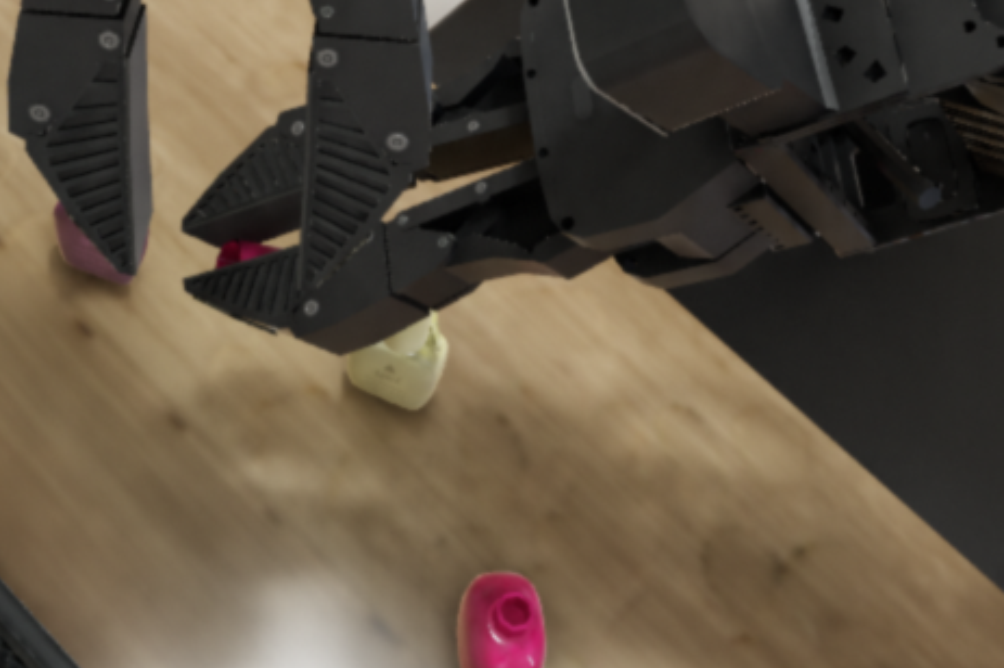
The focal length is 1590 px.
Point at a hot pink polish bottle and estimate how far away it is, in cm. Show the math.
Position in the image: (493, 656)
Edges: (458, 635), (544, 635)
Apparent span = 544 - 458 = 86 px
Real span ≈ 3.2 cm
Depth = focal length * real span / apparent span = 1590 * 3.2 / 86 = 59.2 cm
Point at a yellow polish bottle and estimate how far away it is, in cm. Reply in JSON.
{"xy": [400, 380], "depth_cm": 61.4}
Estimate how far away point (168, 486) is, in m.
0.607
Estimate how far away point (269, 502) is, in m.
0.607
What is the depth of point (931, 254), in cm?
118.8
